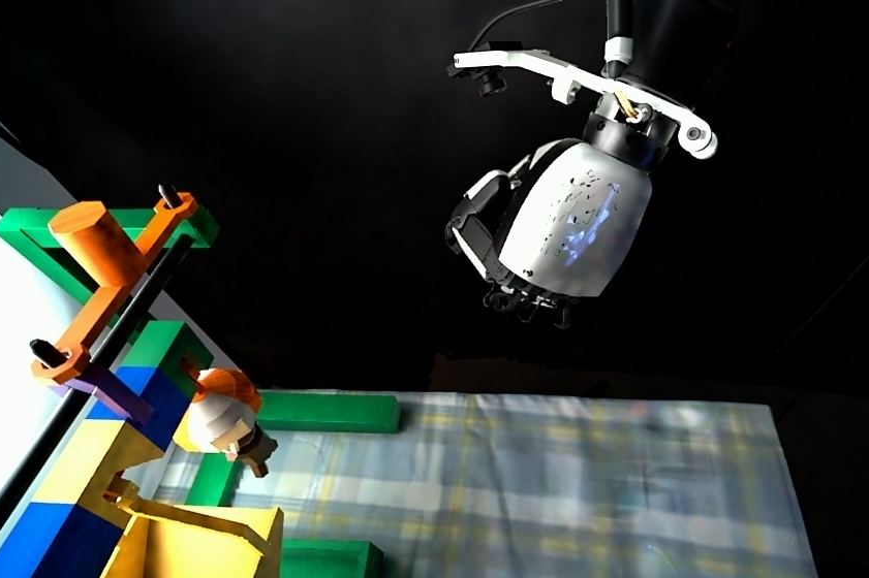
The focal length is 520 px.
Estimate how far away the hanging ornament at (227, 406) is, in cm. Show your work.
Physical span ≈ 4.3 cm
Opposite edges: (220, 451), (233, 369)
Span in the image = √((233 − 220)² + (451 − 369)²) = 83 px
Depth = focal length × physical span ÷ span in the image = 520 × 4.3 ÷ 83 = 26.9 cm
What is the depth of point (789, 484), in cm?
40.6
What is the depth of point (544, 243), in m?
0.288
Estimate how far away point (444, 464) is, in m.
0.430
